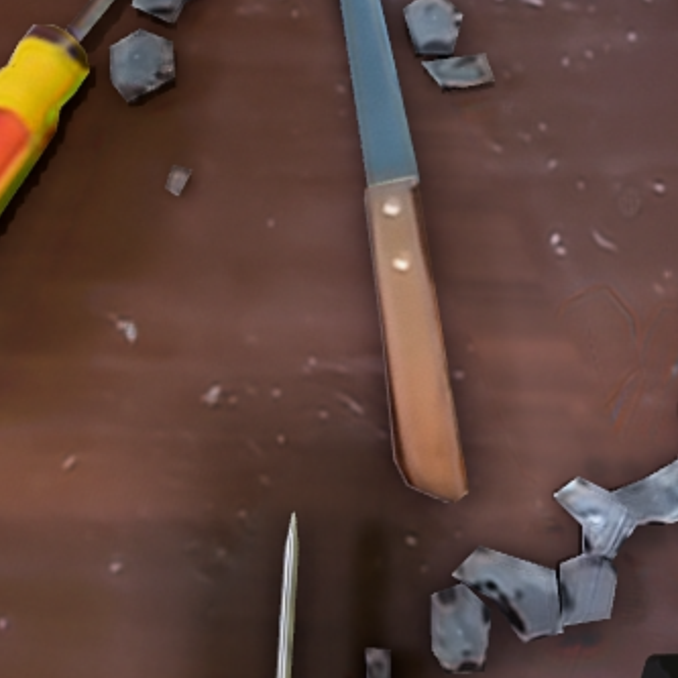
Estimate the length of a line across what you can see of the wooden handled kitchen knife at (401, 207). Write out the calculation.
Physical size ≈ 1.9 cm
Opposite edges: (366, 213), (421, 204)
Apparent size = sqrt((421 - 366)^2 + (213 - 204)^2) = 56 px
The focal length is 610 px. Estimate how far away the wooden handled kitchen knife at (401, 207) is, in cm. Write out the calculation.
Depth = focal length * physical size / apparent size = 610 * 1.9 / 56 = 20.7 cm
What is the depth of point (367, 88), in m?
0.231
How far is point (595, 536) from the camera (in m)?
0.195
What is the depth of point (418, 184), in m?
0.219
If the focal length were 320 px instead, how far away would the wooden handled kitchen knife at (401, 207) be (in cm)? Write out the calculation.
Depth = focal length * physical size / apparent size = 320 * 1.9 / 56 = 10.9 cm
